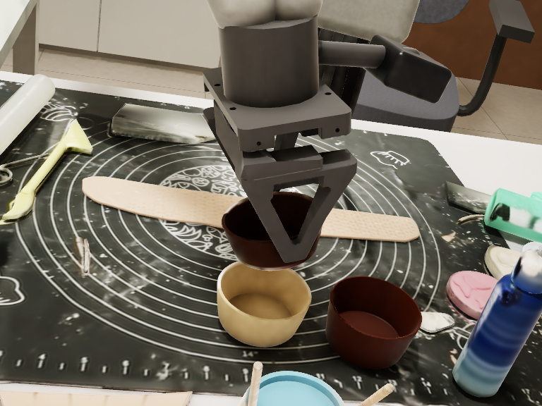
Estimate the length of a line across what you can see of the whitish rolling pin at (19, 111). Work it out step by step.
True size: about 2.6 cm
Edges: (7, 100), (30, 121)
Size in the image = sqrt((30 - 7)^2 + (121 - 100)^2) = 31 px
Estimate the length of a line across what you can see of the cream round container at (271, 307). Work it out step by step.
True size: about 5.9 cm
Edges: (217, 299), (306, 312)
Size in the image = sqrt((306 - 217)^2 + (312 - 299)^2) = 90 px
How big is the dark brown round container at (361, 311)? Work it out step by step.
True size: about 5.9 cm
Edges: (329, 302), (410, 342)
Size in the image = sqrt((410 - 329)^2 + (342 - 302)^2) = 90 px
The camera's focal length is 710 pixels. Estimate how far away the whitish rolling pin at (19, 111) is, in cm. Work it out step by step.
Depth = focal length * true size / size in the image = 710 * 2.6 / 31 = 59.5 cm
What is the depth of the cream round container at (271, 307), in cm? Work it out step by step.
Depth = focal length * true size / size in the image = 710 * 5.9 / 90 = 46.5 cm
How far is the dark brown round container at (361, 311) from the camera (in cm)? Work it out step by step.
Depth = focal length * true size / size in the image = 710 * 5.9 / 90 = 46.5 cm
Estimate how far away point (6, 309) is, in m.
0.454
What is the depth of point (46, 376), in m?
0.415
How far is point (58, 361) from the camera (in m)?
0.427
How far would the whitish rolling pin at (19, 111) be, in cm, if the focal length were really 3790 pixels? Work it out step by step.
Depth = focal length * true size / size in the image = 3790 * 2.6 / 31 = 317.9 cm
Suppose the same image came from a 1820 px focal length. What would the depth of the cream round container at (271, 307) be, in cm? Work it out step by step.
Depth = focal length * true size / size in the image = 1820 * 5.9 / 90 = 119.3 cm
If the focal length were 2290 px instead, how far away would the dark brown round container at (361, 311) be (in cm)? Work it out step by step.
Depth = focal length * true size / size in the image = 2290 * 5.9 / 90 = 150.1 cm
